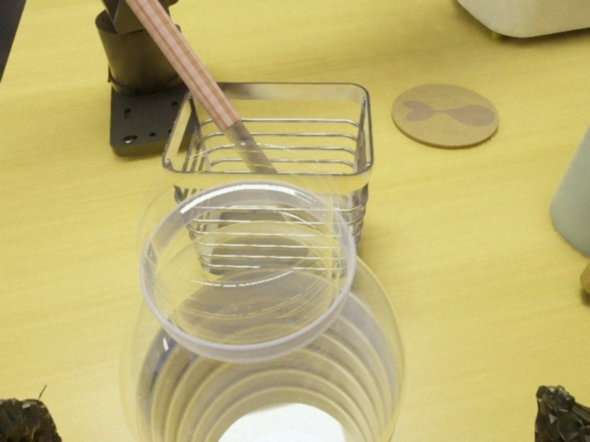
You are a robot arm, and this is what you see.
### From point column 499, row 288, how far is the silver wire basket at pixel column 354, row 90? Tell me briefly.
Around 15.3 cm, point to point.

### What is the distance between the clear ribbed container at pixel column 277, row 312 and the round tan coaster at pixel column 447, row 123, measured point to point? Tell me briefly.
Around 37.4 cm, point to point.

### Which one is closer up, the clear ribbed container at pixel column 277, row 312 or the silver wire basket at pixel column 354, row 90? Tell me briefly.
The clear ribbed container, by the look of it.

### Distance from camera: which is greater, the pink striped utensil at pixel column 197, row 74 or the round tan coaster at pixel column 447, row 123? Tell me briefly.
The round tan coaster is the farther one.

